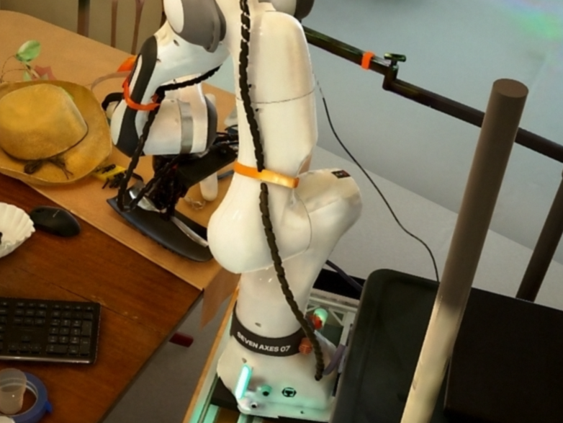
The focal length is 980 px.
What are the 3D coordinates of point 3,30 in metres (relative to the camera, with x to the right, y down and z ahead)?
(-0.713, -0.463, 2.513)

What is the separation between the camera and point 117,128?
1665 millimetres

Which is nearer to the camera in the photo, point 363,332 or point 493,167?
point 493,167

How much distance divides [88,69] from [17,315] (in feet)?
2.869

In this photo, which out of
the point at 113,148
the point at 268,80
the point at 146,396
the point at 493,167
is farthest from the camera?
the point at 146,396

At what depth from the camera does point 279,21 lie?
1298 millimetres

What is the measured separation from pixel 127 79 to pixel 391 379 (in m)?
0.653

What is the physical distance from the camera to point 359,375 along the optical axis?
1.470m

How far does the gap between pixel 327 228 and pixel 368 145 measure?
7.770ft

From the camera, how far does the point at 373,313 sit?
1577 millimetres

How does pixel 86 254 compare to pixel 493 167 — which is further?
pixel 86 254

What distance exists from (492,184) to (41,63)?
1.688 m

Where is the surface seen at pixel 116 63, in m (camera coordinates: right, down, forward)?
(-0.415, -0.374, 2.475)

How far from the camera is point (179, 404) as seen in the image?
2.638 metres

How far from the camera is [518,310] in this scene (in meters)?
1.586

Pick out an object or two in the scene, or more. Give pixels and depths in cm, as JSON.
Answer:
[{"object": "black keyboard", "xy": [43, 334], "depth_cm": 172.3}, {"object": "straw hat", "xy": [30, 126], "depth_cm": 203.0}]

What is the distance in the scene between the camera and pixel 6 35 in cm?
249.7

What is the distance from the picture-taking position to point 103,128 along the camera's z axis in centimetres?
213.0
